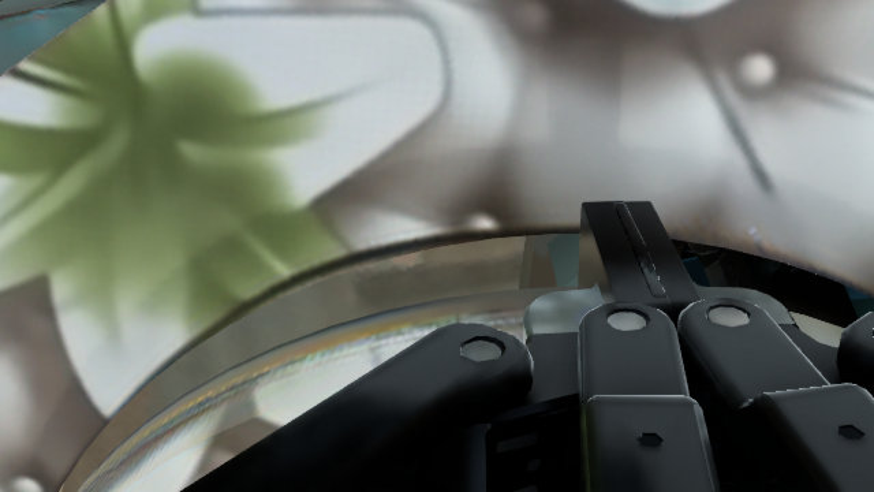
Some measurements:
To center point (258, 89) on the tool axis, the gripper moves 6.1 cm to the left and 2.2 cm up.
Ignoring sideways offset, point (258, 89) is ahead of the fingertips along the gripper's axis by 2.1 cm.
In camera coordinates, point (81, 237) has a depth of 19.2 cm.
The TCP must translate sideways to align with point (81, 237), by 9.6 cm to the left.
